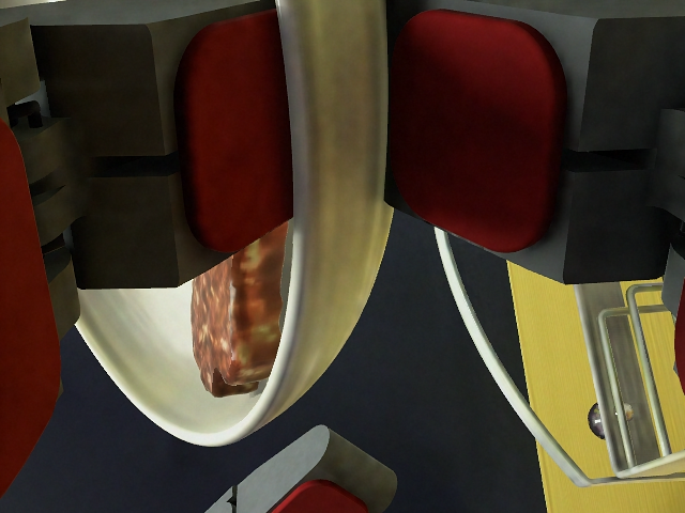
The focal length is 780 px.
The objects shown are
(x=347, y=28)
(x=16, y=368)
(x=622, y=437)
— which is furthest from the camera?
(x=622, y=437)

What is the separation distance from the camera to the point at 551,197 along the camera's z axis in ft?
0.32

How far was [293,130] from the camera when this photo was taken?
0.361ft

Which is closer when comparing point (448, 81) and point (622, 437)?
point (448, 81)

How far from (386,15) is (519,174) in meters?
0.04

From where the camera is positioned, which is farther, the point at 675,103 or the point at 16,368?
the point at 675,103

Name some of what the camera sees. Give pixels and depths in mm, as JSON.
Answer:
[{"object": "white dish rack", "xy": [626, 426], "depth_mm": 284}]

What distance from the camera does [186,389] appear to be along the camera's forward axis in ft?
0.73

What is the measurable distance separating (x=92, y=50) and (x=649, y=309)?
0.861ft

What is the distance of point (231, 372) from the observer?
17.5cm

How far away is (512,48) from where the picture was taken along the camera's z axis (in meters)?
0.10

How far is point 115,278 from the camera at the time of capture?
103 mm

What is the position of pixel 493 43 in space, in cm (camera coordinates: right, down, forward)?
(1.9, -2.7, 9.8)

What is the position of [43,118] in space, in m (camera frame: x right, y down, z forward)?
(-0.036, -0.017, 0.093)

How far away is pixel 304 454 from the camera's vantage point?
0.905 feet

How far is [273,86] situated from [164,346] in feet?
0.49

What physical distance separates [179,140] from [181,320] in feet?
0.51

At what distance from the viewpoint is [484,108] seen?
4.02 inches
